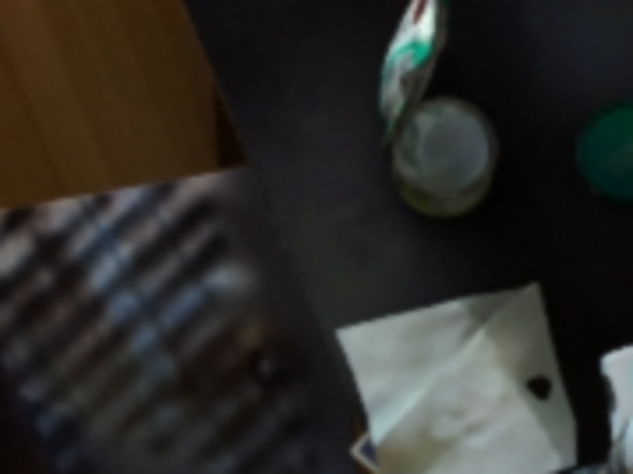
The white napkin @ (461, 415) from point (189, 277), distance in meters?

0.42m

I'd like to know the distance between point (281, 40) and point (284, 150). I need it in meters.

0.10m

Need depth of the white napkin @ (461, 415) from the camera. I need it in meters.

4.06m

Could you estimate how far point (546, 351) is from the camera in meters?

4.08m

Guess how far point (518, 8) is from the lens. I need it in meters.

4.16m

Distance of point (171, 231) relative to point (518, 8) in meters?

0.43m

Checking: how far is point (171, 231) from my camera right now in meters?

4.41m

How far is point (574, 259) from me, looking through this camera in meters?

4.10m

